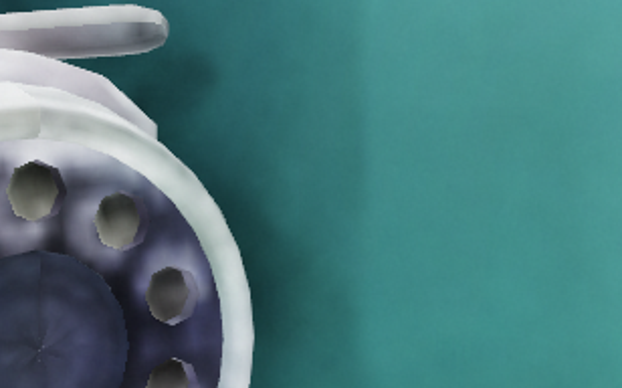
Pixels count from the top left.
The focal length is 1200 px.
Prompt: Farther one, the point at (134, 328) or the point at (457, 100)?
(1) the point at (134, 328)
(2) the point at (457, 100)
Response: (2)

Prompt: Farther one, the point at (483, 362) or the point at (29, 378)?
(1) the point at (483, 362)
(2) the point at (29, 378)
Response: (1)

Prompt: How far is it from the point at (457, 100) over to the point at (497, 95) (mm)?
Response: 6 millimetres

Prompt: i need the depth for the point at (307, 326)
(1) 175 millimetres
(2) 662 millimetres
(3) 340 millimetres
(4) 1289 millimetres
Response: (1)

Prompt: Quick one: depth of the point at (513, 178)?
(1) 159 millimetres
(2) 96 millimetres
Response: (1)

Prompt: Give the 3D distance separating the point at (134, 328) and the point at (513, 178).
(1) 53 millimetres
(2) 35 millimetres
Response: (1)

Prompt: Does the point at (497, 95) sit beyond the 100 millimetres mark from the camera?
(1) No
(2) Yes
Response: (2)

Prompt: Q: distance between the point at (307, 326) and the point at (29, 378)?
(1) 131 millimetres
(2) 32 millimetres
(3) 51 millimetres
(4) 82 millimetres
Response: (3)

